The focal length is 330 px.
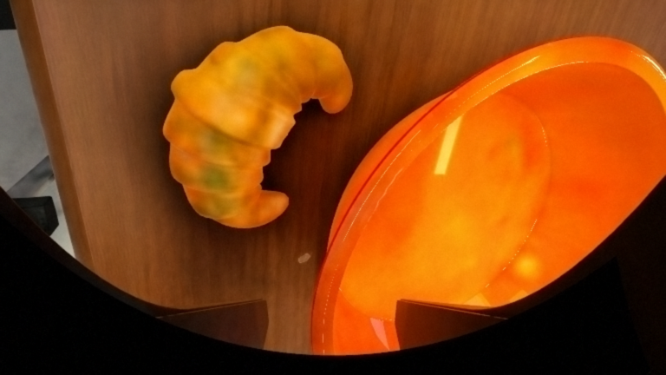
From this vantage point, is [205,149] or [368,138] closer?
[205,149]

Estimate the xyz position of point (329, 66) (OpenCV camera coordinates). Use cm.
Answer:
(-0.1, -3.4, 9.3)

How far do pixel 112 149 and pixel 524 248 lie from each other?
19.9 centimetres

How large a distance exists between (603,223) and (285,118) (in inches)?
6.47

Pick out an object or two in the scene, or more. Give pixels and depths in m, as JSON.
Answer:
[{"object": "lumpy toy", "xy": [263, 82], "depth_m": 0.083}]

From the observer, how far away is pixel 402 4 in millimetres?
109

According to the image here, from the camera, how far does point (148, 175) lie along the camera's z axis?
0.337ft

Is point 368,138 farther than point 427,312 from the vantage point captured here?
Yes

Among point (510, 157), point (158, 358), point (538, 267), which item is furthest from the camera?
point (538, 267)

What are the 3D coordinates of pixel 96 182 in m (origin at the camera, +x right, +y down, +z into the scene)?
(-0.070, -0.001, 0.098)

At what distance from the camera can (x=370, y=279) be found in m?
0.155

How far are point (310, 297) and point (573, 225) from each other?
5.47 inches

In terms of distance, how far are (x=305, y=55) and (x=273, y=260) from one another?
80 millimetres

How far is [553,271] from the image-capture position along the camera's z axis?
6.97 inches

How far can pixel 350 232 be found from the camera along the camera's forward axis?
85 mm

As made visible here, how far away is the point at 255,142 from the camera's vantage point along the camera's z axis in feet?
0.285

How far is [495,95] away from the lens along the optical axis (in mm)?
137

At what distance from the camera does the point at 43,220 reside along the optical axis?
0.656 feet
